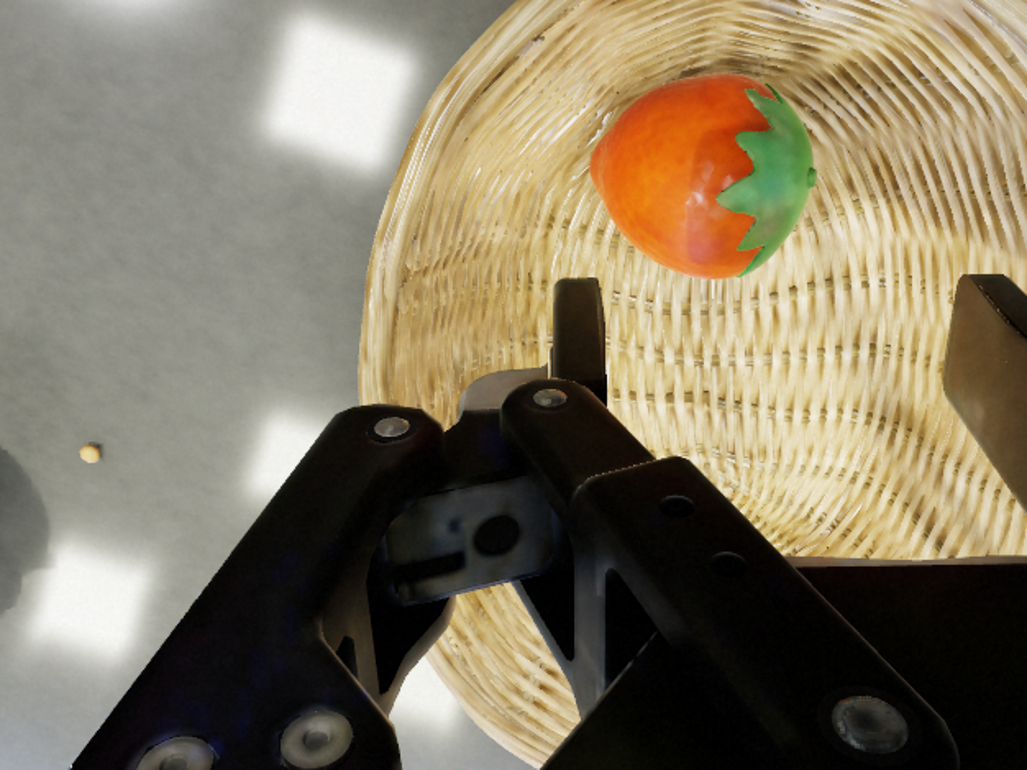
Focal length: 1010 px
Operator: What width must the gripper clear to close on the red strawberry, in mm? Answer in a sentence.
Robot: In reality, the red strawberry is 44 mm wide.
